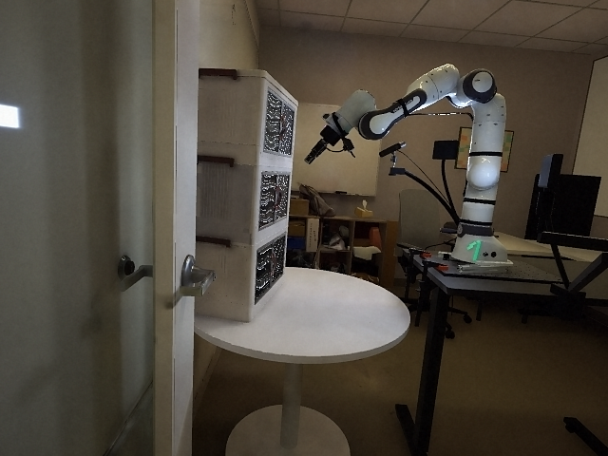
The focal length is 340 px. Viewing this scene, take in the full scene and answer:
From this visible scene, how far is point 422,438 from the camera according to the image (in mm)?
1505

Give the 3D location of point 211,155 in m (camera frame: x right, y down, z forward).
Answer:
(-0.301, -0.236, 1.120)

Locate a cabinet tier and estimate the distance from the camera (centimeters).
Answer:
(253, 100), 106.5 centimeters

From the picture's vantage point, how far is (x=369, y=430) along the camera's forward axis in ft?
5.630

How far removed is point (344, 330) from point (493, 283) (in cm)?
55.2

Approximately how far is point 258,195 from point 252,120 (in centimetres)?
23.6

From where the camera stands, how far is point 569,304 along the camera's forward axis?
108.9 centimetres

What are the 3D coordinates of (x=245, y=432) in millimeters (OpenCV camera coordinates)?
(-275, 963, 1623)

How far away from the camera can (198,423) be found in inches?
66.42

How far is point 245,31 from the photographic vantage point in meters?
2.504

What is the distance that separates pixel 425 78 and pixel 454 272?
72.0cm

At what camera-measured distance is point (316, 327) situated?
3.905ft

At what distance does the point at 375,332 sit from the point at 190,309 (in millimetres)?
630

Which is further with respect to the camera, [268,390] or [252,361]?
[252,361]

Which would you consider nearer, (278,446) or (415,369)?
(278,446)

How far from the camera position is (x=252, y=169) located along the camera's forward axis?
1.097m

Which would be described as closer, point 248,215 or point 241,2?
point 248,215

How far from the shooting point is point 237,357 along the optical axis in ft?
7.517
